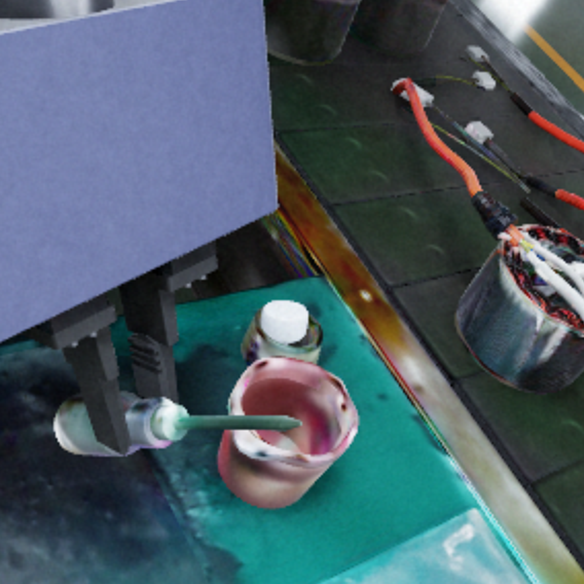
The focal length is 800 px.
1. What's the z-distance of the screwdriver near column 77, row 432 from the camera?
340 mm.
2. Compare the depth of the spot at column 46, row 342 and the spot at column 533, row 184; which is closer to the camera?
The spot at column 46, row 342.
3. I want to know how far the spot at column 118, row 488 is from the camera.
469 mm.
